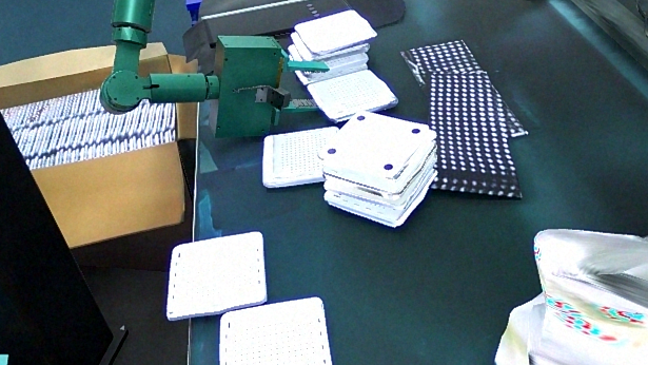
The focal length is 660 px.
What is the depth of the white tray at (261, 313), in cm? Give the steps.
Real size ≈ 11.9 cm
Opposite edges: (220, 331), (326, 331)
Apparent size = 326 − 220 = 106 px
Depth = focal length × real size / apparent size = 660 × 11.9 / 106 = 74.1 cm
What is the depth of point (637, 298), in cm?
49.0
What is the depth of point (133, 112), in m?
1.55
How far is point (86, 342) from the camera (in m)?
1.14
